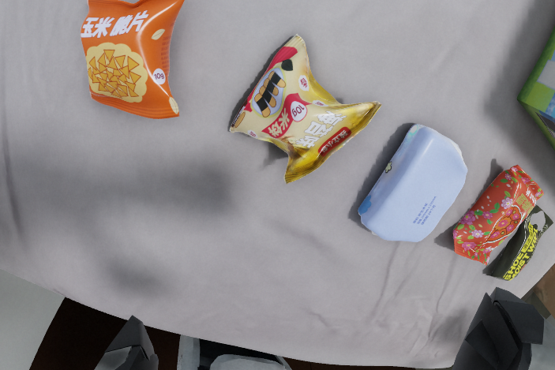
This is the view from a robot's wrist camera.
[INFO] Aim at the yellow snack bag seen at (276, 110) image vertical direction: up
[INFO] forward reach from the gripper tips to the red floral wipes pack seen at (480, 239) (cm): 17
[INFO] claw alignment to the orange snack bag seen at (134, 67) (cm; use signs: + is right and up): -10, +11
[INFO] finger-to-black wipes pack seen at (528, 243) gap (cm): 39
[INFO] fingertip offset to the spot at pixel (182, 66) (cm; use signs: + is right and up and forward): -9, +12, +13
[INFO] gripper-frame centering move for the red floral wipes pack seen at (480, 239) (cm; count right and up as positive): +20, -5
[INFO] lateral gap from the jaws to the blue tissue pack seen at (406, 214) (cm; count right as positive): +9
